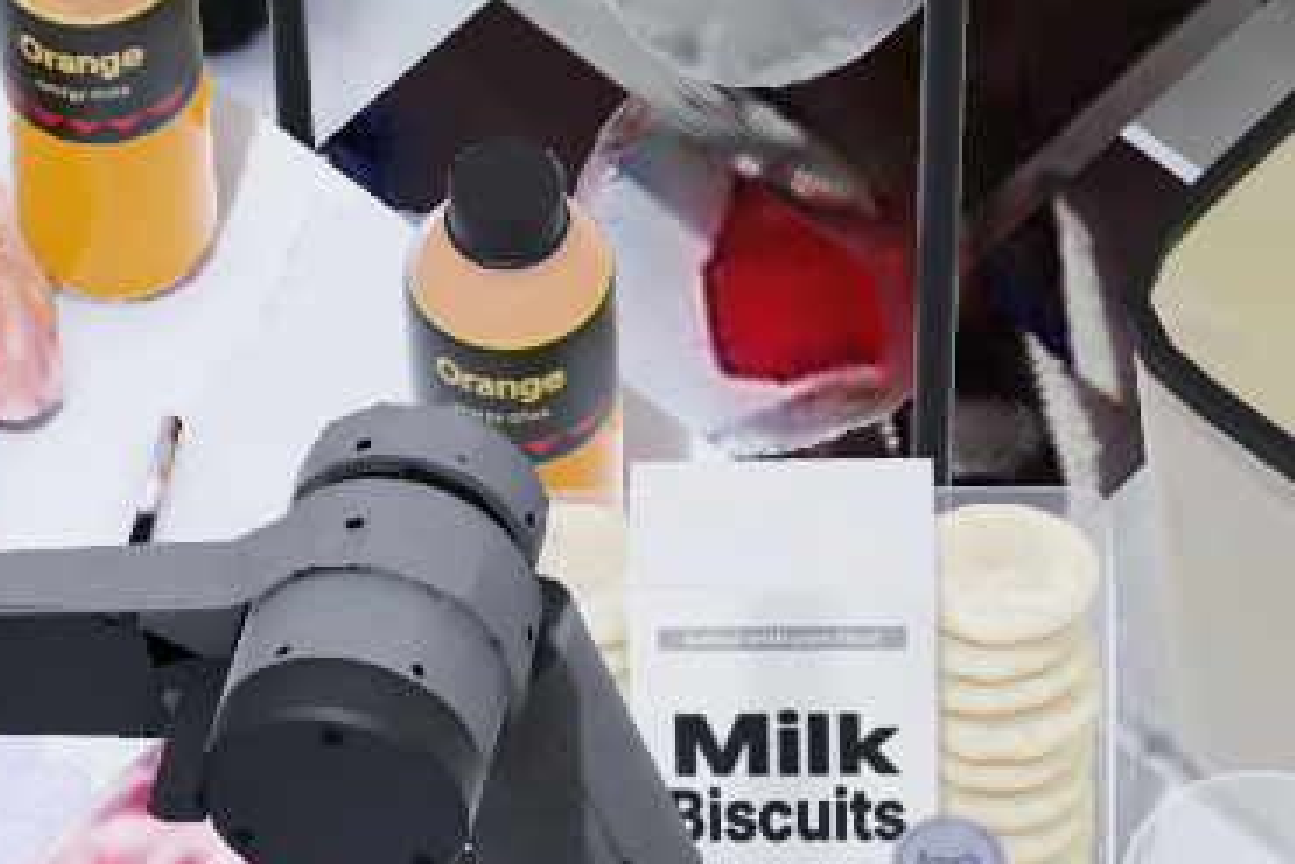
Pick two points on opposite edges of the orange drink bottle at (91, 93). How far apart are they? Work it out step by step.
Real size ~ 5.6 cm
Edges: (4, 102), (206, 83)
Size in the image = sqrt((206 - 4)**2 + (102 - 83)**2) = 203 px
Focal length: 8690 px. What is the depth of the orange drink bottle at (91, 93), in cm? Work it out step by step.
Depth = focal length * real size / size in the image = 8690 * 5.6 / 203 = 239.7 cm
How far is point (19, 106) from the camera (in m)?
2.404
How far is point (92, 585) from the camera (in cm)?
191.4
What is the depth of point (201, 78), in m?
2.413
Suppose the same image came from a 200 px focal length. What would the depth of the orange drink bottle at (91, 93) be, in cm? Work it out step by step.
Depth = focal length * real size / size in the image = 200 * 5.6 / 203 = 5.5 cm
